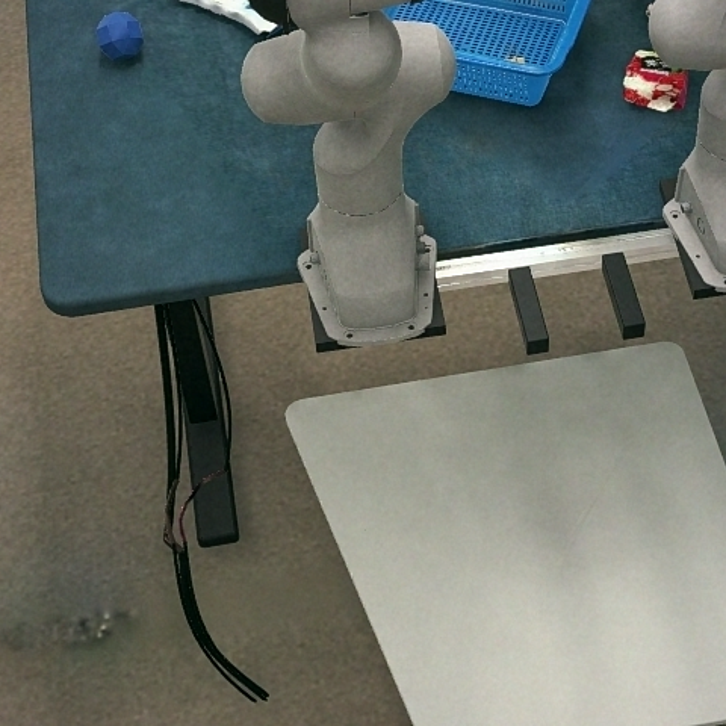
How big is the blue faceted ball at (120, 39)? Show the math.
Actual span ≈ 6.9 cm
Edges: (120, 12), (120, 60)
Apparent span = 60 - 12 = 48 px
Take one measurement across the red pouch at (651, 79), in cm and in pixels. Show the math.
Actual span ≈ 9.0 cm
Edges: (626, 73), (686, 88)
Apparent span = sqrt((686 - 626)^2 + (88 - 73)^2) = 62 px
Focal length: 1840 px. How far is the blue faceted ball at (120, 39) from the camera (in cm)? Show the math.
Distance from the camera = focal length * actual span / apparent span = 1840 * 6.9 / 48 = 264.5 cm
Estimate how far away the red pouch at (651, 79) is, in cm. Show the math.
Distance from the camera = focal length * actual span / apparent span = 1840 * 9.0 / 62 = 267.1 cm
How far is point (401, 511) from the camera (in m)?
2.904
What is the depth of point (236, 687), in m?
2.894
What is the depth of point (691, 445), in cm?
296.9
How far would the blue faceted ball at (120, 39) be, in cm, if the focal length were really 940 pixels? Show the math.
Distance from the camera = focal length * actual span / apparent span = 940 * 6.9 / 48 = 135.1 cm
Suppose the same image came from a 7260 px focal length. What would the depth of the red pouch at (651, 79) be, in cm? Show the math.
Distance from the camera = focal length * actual span / apparent span = 7260 * 9.0 / 62 = 1053.9 cm
